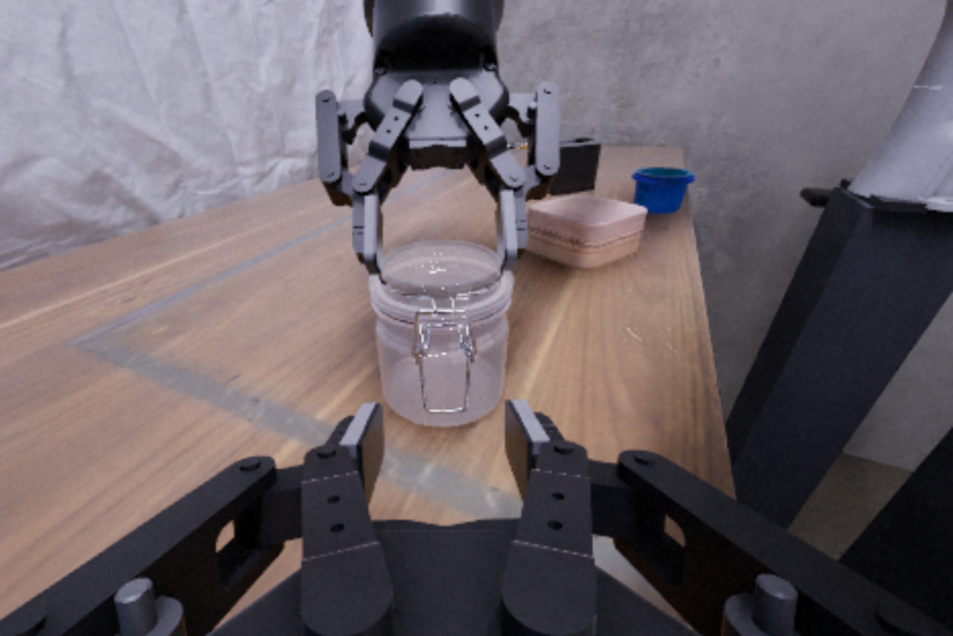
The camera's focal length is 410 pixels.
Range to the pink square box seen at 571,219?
around 16.3 inches
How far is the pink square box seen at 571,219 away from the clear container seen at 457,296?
around 10.7 inches
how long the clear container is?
around 4.3 inches
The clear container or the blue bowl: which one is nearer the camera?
the clear container
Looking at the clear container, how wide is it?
around 2.9 inches
